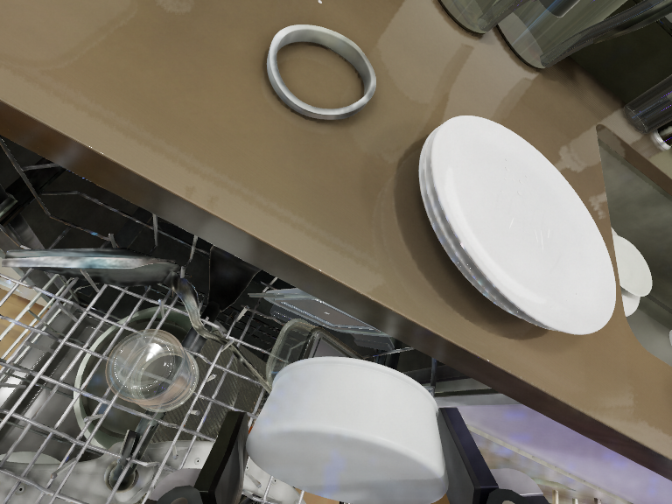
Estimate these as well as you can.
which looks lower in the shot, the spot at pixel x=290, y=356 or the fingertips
In the shot, the fingertips appear lower than the spot at pixel x=290, y=356.
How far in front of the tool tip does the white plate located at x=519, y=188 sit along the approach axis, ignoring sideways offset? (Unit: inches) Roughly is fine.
Still 7 inches.
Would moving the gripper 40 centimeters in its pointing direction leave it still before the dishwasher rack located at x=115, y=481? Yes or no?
no
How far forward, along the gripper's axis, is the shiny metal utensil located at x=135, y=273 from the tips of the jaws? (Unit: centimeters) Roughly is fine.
Roughly 29 centimeters.
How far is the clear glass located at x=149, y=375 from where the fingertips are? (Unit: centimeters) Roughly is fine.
The clear glass located at x=149, y=375 is 22 centimeters away.
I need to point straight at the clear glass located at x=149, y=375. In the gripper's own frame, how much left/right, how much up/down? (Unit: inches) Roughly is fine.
In gripper coordinates, pointing the fingers straight at the clear glass located at x=149, y=375 calls for a shift of 6 inches left and 3 inches down.
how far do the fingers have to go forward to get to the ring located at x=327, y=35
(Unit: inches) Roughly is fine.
Close to 8 inches.
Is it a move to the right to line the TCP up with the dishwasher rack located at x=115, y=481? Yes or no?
no
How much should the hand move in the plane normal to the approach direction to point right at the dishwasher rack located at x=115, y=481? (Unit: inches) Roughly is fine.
It's 10 inches left and 9 inches down in the gripper's frame.
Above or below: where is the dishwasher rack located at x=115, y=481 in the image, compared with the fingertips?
In the image, the dishwasher rack located at x=115, y=481 is below the fingertips.
